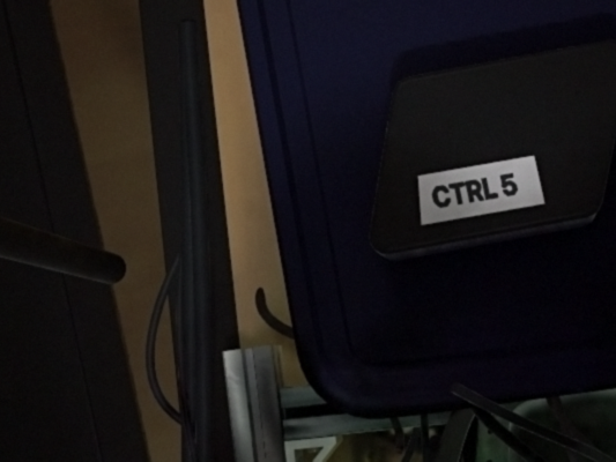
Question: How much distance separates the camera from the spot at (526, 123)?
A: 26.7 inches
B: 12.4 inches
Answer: A

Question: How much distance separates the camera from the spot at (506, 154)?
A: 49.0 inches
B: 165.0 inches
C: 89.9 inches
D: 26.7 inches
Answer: D

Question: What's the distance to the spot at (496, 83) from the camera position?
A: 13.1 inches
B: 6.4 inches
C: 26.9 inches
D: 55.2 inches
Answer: C

